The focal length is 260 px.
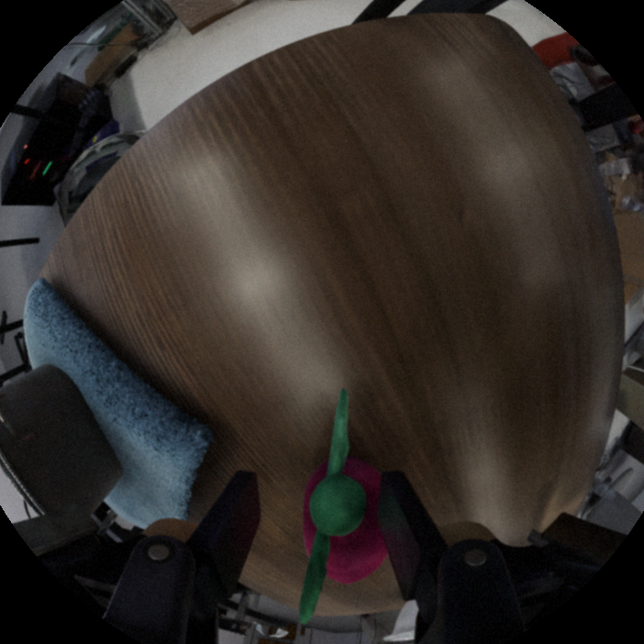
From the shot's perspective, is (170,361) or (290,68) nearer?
(290,68)

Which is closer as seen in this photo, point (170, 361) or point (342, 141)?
point (342, 141)

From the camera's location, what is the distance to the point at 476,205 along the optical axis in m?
0.085

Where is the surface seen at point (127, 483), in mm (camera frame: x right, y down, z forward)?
(-129, 107, 112)

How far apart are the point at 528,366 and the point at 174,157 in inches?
7.87

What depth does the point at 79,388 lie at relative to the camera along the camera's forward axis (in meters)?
0.092

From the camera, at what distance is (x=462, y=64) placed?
0.065 m

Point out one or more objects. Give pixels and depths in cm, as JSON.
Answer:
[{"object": "steel pot", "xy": [61, 429], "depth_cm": 7.0}, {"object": "pink plush toy", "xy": [349, 488], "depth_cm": 5.9}, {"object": "light blue towel", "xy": [133, 424], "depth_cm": 9.3}]

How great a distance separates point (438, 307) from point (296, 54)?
5.22 inches

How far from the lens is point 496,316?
0.315 ft

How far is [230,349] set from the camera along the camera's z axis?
110mm

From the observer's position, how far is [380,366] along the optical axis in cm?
10.6

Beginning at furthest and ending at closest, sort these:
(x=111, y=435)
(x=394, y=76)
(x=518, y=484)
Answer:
1. (x=518, y=484)
2. (x=111, y=435)
3. (x=394, y=76)

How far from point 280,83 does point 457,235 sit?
3.95 inches

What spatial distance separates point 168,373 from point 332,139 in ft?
0.441

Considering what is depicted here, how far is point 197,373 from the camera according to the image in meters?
0.115

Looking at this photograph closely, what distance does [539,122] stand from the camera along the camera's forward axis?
6.7 centimetres

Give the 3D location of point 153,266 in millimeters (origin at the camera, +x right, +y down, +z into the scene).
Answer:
(-80, -26, 103)
